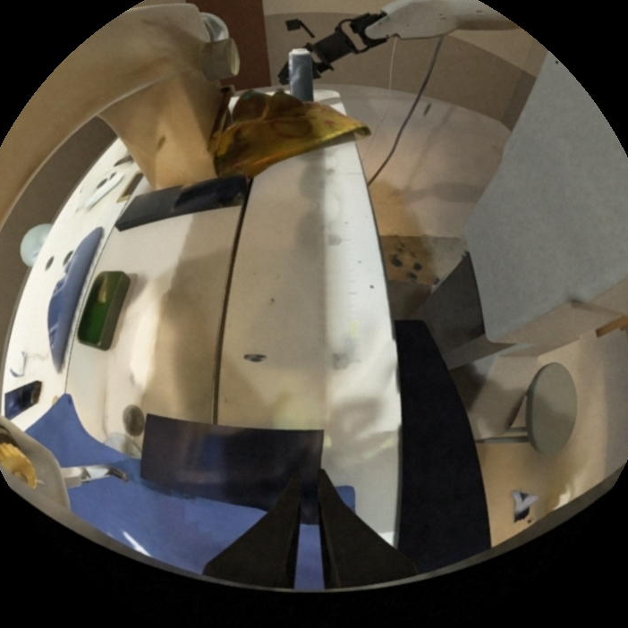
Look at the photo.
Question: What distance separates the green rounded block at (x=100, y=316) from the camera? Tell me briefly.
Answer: Somewhere near 153 millimetres.

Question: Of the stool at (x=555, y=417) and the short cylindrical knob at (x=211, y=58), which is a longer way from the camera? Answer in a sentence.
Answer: That's the stool.

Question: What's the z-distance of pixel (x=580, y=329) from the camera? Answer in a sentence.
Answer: I'd say 152 millimetres.

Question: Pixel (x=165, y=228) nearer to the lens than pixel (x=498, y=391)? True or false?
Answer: True.

